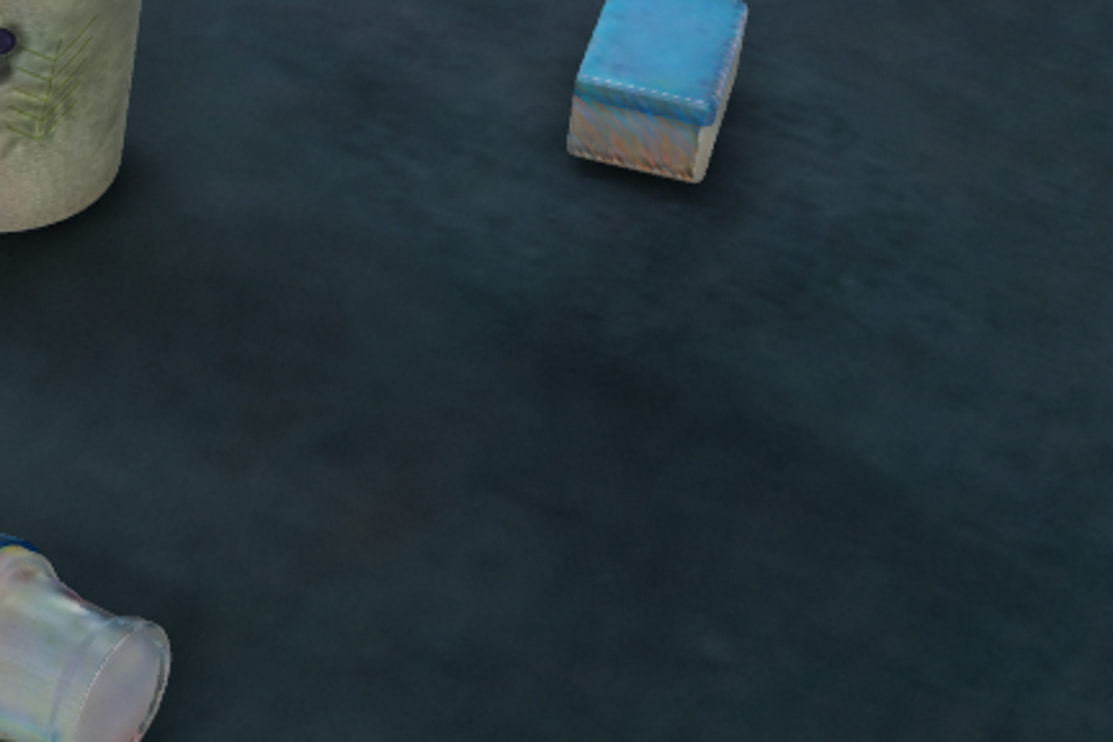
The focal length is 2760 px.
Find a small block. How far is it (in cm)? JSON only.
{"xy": [665, 37], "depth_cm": 61.5}
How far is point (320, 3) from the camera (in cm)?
65.0
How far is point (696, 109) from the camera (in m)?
0.60
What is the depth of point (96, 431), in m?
0.55
